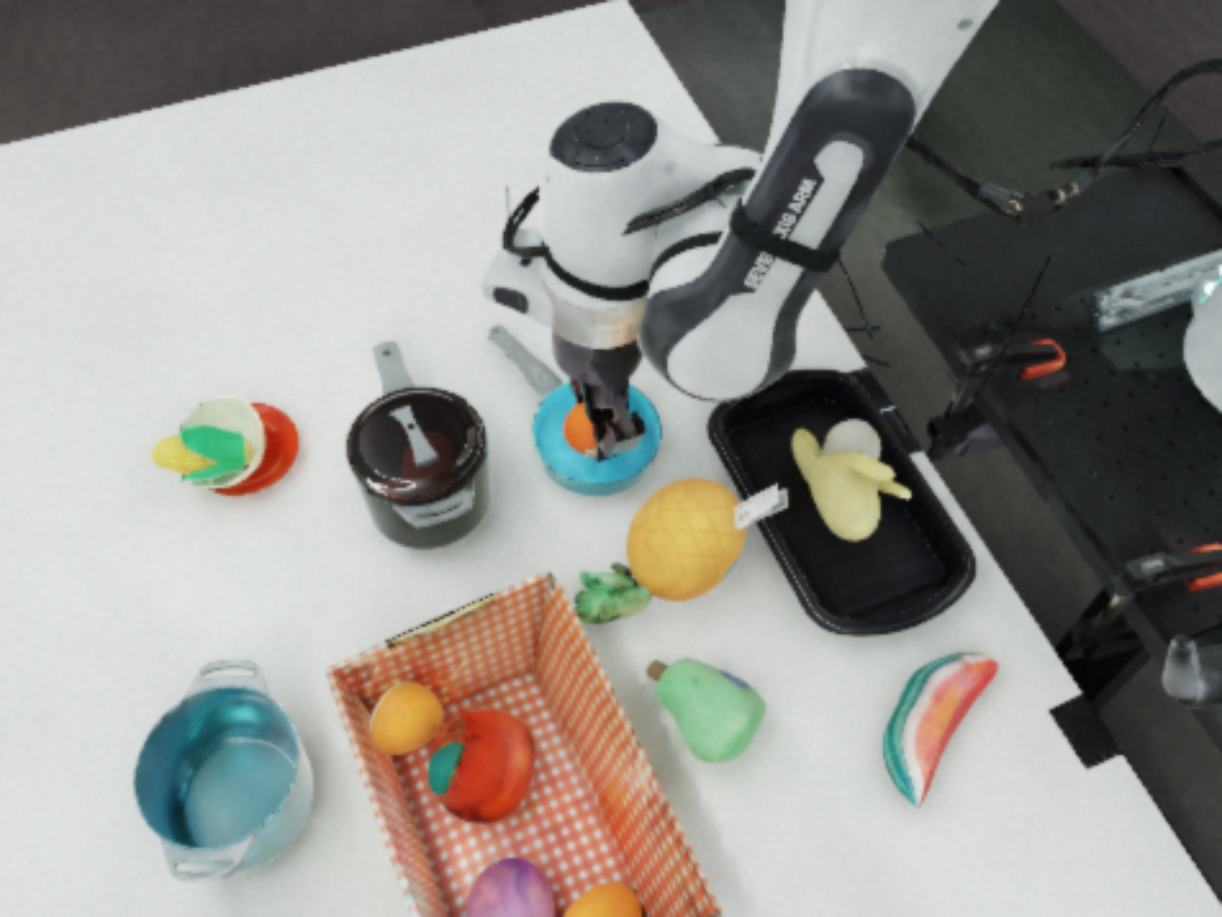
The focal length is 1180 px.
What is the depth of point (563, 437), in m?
1.07
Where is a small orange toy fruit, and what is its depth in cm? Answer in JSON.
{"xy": [396, 717], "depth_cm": 82.6}
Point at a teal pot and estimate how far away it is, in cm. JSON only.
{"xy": [193, 784], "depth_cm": 88.2}
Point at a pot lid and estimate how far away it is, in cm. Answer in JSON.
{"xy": [445, 435], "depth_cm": 95.2}
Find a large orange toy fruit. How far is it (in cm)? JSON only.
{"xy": [673, 525], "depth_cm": 89.5}
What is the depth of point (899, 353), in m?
2.08
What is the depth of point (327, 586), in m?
0.98
